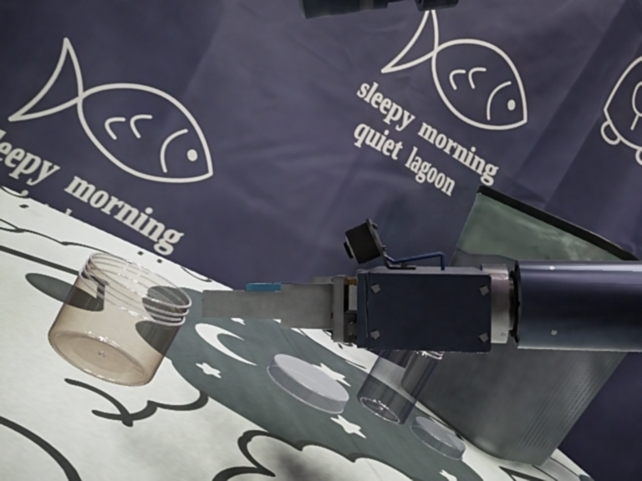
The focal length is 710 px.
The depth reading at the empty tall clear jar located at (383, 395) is 73 cm.
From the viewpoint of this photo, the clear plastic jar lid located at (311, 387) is 65 cm away.
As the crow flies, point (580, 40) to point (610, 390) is 53 cm.
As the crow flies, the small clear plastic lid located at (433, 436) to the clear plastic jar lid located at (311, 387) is 16 cm.
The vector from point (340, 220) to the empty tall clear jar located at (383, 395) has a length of 33 cm.
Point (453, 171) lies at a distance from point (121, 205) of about 47 cm.
